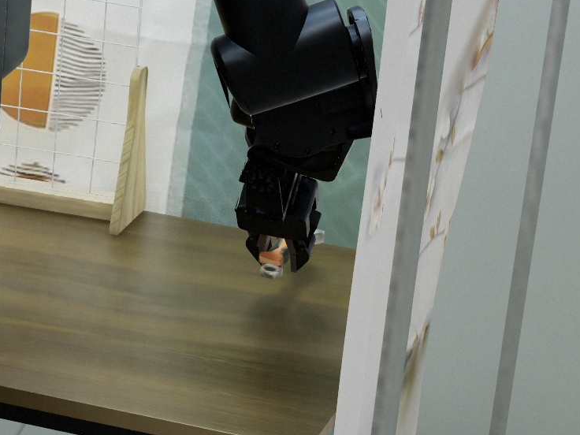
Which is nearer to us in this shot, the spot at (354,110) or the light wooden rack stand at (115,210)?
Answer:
The spot at (354,110)
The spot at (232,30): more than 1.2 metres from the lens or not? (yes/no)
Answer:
Yes
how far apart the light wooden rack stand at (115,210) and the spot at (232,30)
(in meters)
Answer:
0.76 metres
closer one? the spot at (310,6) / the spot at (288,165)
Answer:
The spot at (310,6)
